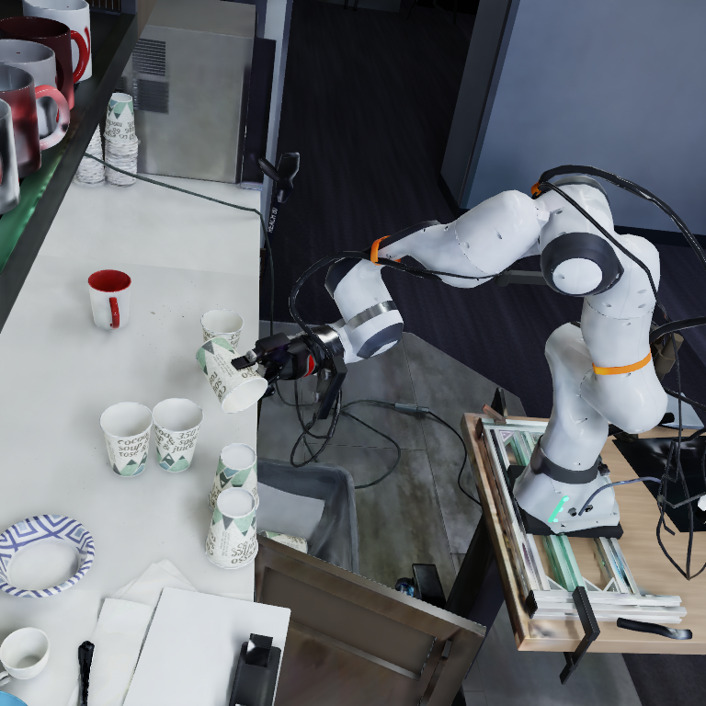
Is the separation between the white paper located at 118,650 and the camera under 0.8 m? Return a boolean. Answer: False
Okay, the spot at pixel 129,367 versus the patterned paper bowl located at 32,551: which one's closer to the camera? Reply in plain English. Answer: The patterned paper bowl located at 32,551 is the nearer one.
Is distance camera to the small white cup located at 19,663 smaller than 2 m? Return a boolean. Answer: True
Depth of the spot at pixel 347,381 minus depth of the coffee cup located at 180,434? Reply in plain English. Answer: 1.74 m more distance.
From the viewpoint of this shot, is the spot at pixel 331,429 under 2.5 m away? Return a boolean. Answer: True
